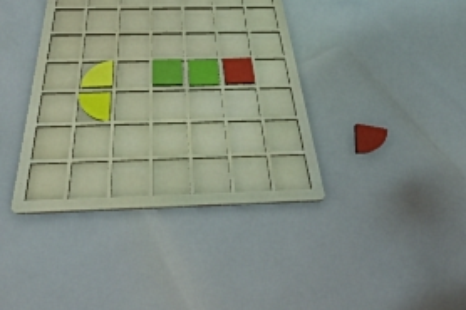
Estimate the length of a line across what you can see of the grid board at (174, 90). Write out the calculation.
Physical span ~ 21.9 cm
Endpoints: (30, 97), (300, 85)
Span in pixels = sqrt((300 - 30)**2 + (97 - 85)**2) = 270 px
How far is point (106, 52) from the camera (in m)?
0.275
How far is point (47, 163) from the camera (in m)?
0.231
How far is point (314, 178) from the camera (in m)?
0.233
